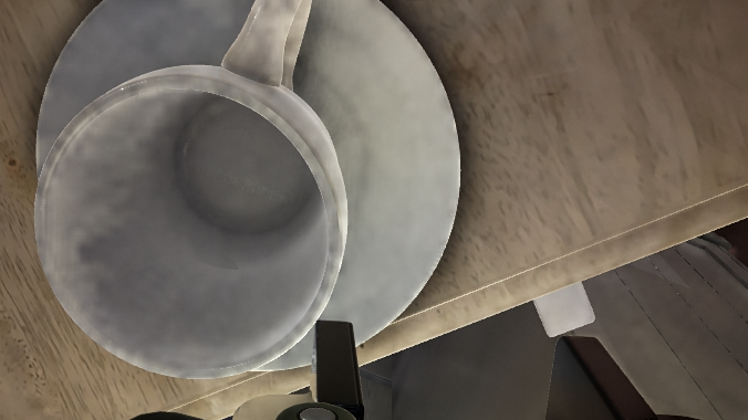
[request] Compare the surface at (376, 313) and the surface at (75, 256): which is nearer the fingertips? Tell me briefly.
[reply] Looks like the surface at (75, 256).
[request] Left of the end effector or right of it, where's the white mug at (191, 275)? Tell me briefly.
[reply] That's left.
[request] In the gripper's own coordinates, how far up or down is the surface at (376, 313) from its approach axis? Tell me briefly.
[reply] Move 66 mm down.
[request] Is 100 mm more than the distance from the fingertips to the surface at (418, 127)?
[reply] Nope
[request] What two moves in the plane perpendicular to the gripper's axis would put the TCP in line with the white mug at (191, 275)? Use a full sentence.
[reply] Move the gripper 71 mm to the left and 40 mm down.
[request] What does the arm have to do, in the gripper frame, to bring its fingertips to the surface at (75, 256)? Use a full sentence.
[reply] Shift 102 mm to the left, 18 mm down and 125 mm forward.
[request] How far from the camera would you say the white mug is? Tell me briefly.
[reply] Looks like 344 mm.
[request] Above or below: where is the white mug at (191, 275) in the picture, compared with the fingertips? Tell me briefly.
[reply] In the picture, the white mug at (191, 275) is above the fingertips.
